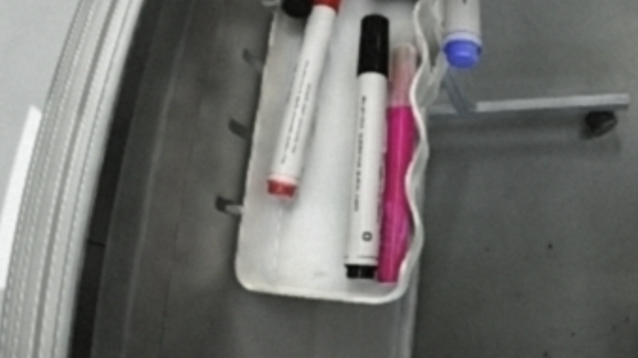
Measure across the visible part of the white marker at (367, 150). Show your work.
Actual span ≈ 10.5 cm
Edge pixels: (360, 280), (372, 73)
Span in pixels = √((372 − 360)² + (280 − 73)²) = 207 px
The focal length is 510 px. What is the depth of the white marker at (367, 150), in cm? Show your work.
Depth = focal length × actual span / span in pixels = 510 × 10.5 / 207 = 25.9 cm
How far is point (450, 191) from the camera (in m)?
0.896
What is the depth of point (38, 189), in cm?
11.1
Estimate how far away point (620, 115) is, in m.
0.805
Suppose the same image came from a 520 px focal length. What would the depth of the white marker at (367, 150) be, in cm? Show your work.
Depth = focal length × actual span / span in pixels = 520 × 10.5 / 207 = 26.4 cm
